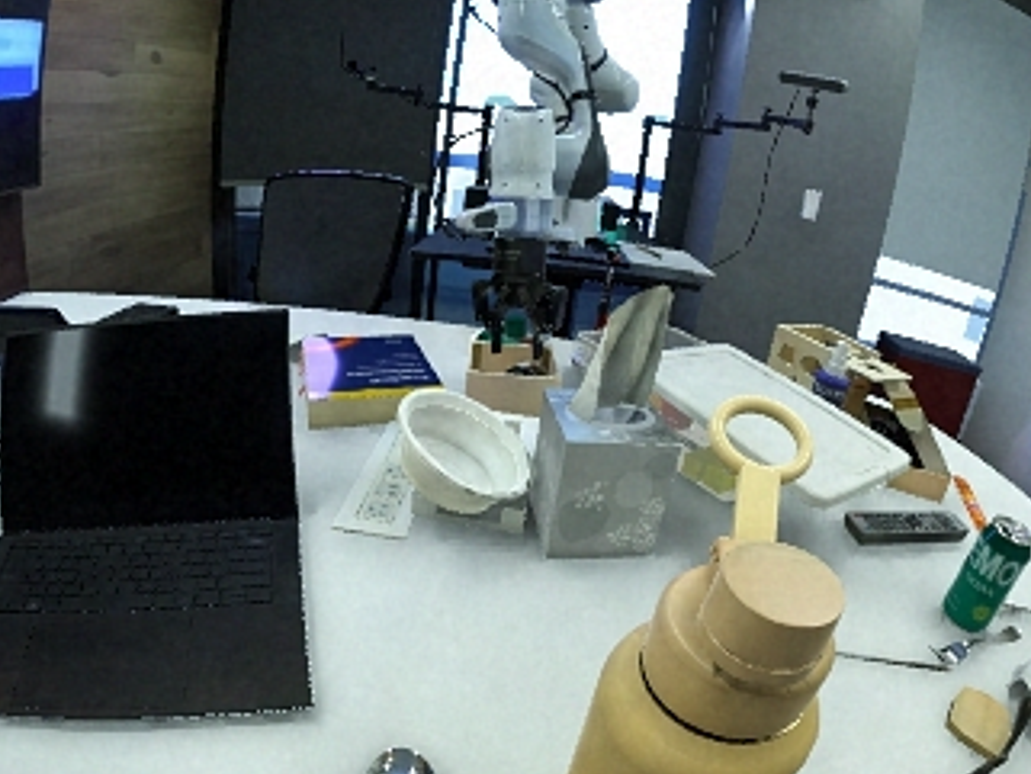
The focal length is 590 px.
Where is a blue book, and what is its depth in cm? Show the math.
Pixel: (390, 374)
Edge pixels: (305, 384), (439, 378)
Size in pixels = sqrt((439 - 305)^2 + (384 - 378)^2) = 134 px
True size ≈ 18.6 cm
Depth = focal length * true size / size in pixels = 590 * 18.6 / 134 = 81.9 cm
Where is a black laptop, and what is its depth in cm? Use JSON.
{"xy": [91, 537], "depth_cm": 44.9}
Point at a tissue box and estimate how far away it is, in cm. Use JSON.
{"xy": [621, 499], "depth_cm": 53.5}
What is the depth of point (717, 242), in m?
2.027
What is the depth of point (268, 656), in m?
0.385
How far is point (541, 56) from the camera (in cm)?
75.0
